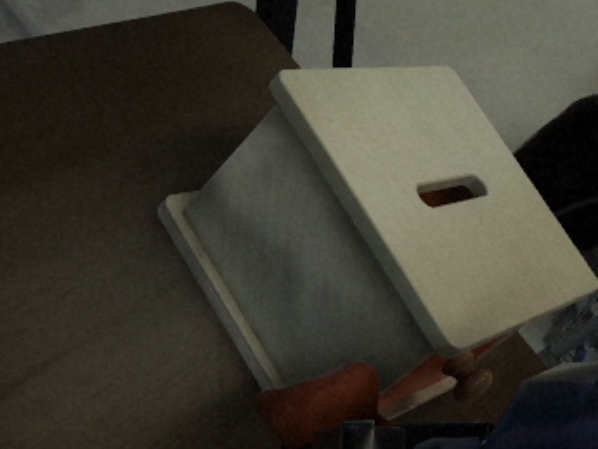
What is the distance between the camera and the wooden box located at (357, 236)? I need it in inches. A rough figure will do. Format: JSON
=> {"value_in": 18}
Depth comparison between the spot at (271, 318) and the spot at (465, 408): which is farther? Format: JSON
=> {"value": "spot at (465, 408)"}
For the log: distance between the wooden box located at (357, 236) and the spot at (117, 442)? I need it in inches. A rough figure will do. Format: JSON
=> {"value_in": 5}
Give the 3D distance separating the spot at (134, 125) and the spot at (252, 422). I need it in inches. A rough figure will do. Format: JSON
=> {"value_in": 7}
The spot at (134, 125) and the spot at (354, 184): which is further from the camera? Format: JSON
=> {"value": "spot at (134, 125)"}
